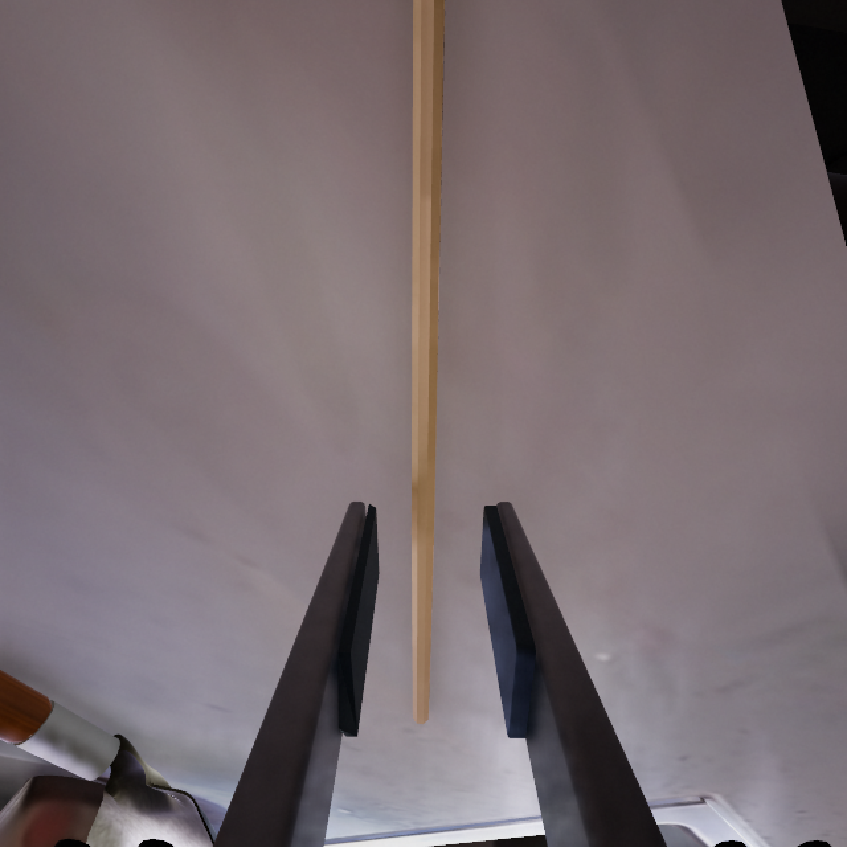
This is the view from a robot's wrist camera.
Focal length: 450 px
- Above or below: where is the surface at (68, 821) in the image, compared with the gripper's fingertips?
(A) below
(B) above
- A
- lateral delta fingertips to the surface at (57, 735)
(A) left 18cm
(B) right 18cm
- A
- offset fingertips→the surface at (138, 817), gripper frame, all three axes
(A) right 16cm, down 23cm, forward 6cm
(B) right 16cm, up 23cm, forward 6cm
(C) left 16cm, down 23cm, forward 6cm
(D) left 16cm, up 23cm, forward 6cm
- C
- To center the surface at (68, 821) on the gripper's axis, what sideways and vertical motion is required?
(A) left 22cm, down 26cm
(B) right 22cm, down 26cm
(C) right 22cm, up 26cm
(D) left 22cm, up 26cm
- A
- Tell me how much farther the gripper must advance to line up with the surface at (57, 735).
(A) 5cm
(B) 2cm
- A
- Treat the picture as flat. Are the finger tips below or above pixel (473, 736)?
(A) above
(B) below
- A
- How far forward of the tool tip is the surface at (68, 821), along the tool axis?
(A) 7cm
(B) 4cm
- A
